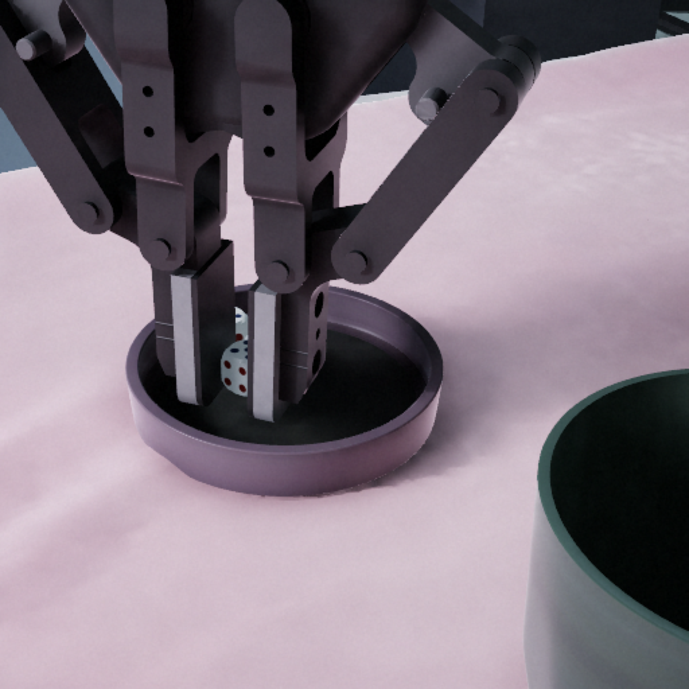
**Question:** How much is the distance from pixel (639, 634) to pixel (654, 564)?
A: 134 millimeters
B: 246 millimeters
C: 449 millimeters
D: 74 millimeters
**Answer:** D

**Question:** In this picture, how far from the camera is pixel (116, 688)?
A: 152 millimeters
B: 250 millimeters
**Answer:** B

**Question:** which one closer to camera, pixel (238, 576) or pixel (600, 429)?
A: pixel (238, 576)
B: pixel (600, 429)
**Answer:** B

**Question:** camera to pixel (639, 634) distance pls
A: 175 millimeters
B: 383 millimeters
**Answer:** A

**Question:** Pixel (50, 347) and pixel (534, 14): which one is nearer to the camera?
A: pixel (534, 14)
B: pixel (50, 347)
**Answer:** B

